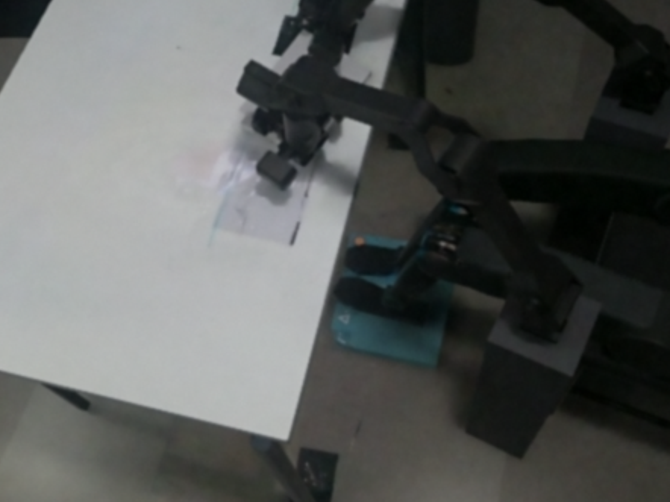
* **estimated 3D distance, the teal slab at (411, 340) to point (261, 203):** 0.75 meters.
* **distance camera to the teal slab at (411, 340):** 1.81 meters.
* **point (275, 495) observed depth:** 1.70 meters.
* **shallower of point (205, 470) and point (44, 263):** Point (44, 263).
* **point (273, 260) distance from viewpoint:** 1.16 meters.
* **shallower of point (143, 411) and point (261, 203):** Point (261, 203).
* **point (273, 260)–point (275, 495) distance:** 0.79 meters.
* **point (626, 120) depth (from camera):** 1.35 meters.
